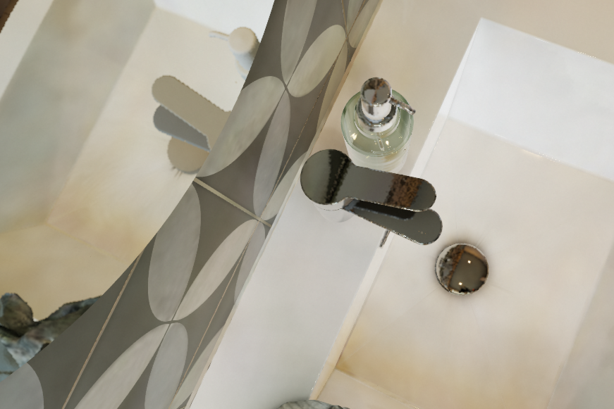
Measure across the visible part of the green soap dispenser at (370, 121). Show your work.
Real span ≈ 7.0 cm
Edges: (341, 116), (413, 130)
Apparent span = sqrt((413 - 341)^2 + (130 - 116)^2) = 73 px
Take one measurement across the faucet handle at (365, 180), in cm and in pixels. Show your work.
Real span ≈ 11.3 cm
Edges: (300, 179), (427, 181)
Apparent span = sqrt((427 - 300)^2 + (181 - 179)^2) = 127 px
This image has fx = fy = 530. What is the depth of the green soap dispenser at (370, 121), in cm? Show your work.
Depth = focal length * real span / apparent span = 530 * 7.0 / 73 = 50.8 cm
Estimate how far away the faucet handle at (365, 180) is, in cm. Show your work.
Depth = focal length * real span / apparent span = 530 * 11.3 / 127 = 47.2 cm
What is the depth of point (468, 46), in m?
0.636
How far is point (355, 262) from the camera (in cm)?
60.8
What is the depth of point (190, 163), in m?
0.325
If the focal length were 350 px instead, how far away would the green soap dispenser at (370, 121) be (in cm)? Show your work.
Depth = focal length * real span / apparent span = 350 * 7.0 / 73 = 33.6 cm
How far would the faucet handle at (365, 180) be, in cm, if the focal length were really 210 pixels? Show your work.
Depth = focal length * real span / apparent span = 210 * 11.3 / 127 = 18.7 cm
